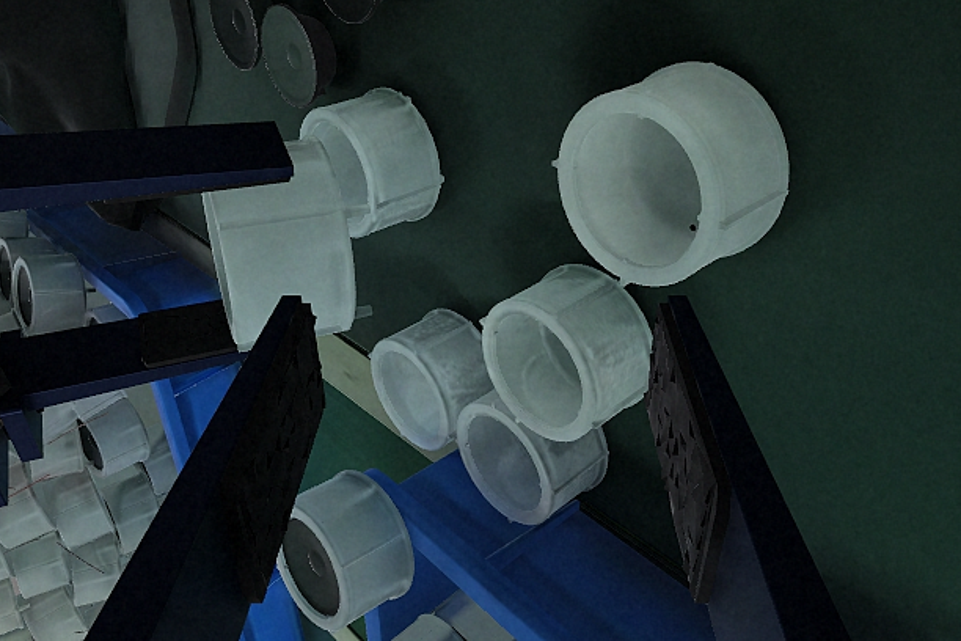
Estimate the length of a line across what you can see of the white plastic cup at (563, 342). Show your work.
Physical size ≈ 6.1 cm
Opposite edges: (529, 287), (610, 418)
Apparent size = √((610 − 529)² + (418 − 287)²) = 154 px
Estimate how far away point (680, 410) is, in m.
0.130
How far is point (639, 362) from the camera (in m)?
0.309
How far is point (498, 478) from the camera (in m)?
0.386
